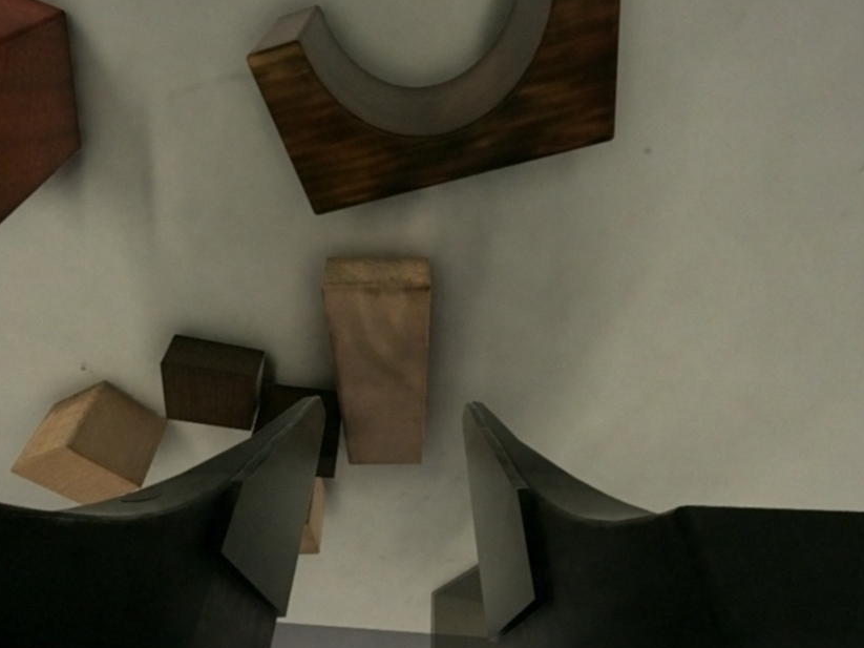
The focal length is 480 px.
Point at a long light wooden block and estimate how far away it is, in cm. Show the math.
Location: (376, 327)
Edge pixels: (332, 361), (427, 361)
Apparent span = 427 - 332 = 95 px
Real span: about 3.0 cm
Depth = focal length * real span / apparent span = 480 * 3.0 / 95 = 15.2 cm
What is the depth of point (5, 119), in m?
0.09
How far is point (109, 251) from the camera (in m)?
0.14
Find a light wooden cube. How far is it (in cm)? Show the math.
Location: (95, 441)
Edge pixels: (63, 496), (129, 396)
Apparent span = sqrt((129 - 63)^2 + (496 - 396)^2) = 120 px
Real span: about 4.2 cm
Depth = focal length * real span / apparent span = 480 * 4.2 / 120 = 16.8 cm
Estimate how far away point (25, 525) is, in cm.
4.3
